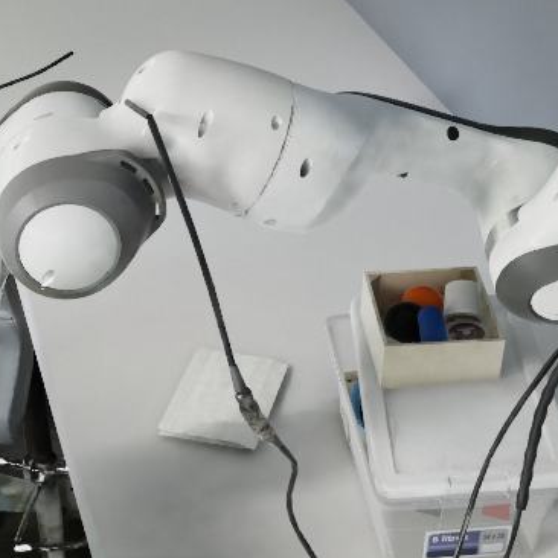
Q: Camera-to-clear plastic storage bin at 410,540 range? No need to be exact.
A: 1.5 meters.
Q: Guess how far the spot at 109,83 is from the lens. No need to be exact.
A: 2.5 meters.
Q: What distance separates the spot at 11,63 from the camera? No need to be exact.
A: 2.6 meters.
